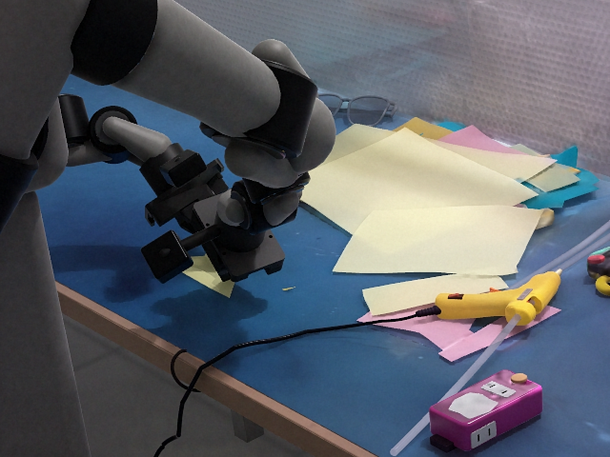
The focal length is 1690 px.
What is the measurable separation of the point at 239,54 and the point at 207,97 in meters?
0.048

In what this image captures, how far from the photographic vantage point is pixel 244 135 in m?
1.369

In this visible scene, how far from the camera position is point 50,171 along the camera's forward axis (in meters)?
1.318

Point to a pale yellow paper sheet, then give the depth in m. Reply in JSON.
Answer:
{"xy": [425, 289], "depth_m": 1.823}

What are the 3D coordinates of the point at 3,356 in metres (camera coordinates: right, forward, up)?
(-0.245, 1.366, -0.104)

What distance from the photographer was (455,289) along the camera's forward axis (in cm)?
181.4

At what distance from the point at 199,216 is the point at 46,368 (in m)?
0.473

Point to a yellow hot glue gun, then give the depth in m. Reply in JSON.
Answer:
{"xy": [538, 292], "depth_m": 1.737}

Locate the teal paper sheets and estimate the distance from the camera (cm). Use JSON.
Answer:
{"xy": [565, 191], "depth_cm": 199.8}

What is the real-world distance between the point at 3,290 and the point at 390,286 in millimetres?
597

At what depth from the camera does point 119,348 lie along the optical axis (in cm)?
342.8

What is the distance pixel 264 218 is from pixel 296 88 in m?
0.352

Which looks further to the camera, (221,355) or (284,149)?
(221,355)

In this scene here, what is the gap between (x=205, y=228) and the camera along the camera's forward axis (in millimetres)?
1798

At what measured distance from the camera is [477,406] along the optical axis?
5.043 feet

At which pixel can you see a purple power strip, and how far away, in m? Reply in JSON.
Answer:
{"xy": [490, 395], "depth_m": 1.556}

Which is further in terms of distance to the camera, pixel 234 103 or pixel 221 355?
pixel 221 355

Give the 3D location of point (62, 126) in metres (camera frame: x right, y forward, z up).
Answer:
(-0.190, 1.322, 0.080)

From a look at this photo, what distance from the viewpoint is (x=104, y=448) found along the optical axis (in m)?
3.077

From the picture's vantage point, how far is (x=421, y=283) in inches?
72.42

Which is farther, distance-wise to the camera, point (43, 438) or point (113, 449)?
point (113, 449)
